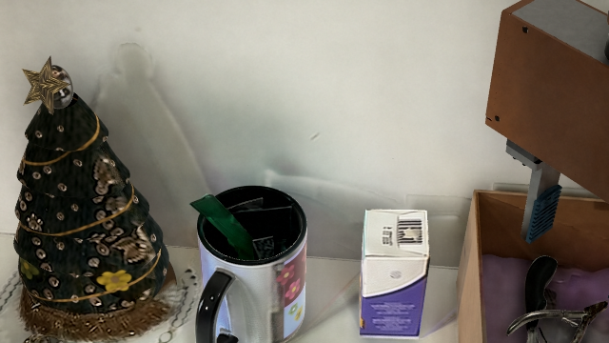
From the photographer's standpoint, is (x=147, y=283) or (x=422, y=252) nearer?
(x=422, y=252)

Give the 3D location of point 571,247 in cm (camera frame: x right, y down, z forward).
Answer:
(21.2, 6.0, 72.1)

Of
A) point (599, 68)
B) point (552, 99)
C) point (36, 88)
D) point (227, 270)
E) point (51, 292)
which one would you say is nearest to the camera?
point (599, 68)

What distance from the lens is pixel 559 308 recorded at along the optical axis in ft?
2.316

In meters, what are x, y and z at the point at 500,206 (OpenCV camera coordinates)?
(0.151, 0.027, 0.700)

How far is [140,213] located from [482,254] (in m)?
0.275

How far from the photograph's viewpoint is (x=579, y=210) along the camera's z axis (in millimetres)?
695

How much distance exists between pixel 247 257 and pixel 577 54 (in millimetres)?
307

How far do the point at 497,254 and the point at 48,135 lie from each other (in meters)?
0.362

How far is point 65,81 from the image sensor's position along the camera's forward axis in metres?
0.607

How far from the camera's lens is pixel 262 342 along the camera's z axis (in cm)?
70.0

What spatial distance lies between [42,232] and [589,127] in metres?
0.398

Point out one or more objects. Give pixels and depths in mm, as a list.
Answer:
- dark small ornamental tree (109, 271): 692 mm
- metal nippers (592, 313): 691 mm
- dark translucent strip (244, 206): 684 mm
- green strip (215, 213): 674 mm

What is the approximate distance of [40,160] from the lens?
64.9cm

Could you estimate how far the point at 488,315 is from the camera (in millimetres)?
697

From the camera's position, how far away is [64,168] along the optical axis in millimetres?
647

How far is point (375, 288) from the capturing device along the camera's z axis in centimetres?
68.0

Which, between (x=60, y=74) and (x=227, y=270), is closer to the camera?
(x=60, y=74)
